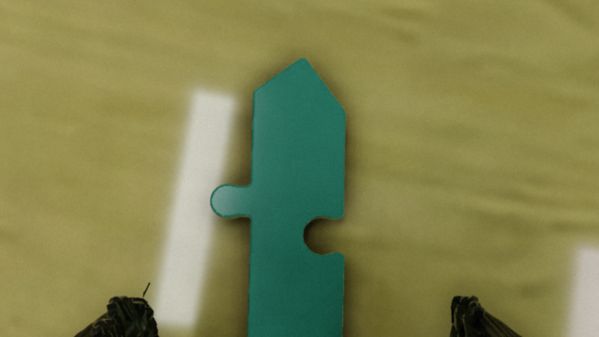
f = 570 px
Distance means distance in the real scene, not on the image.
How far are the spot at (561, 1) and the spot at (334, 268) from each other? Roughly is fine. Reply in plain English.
I get 0.09 metres.
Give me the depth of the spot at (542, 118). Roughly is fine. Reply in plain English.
The depth is 0.14 metres.
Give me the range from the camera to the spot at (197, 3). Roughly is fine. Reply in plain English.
0.14 metres or so.
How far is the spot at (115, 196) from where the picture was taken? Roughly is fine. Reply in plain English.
Looks like 0.14 metres.
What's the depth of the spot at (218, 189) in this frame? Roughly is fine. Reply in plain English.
Maybe 0.13 metres.
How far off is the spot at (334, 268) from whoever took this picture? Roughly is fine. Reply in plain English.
0.13 metres from the camera.
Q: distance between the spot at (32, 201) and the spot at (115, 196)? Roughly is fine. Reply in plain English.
roughly 0.02 metres
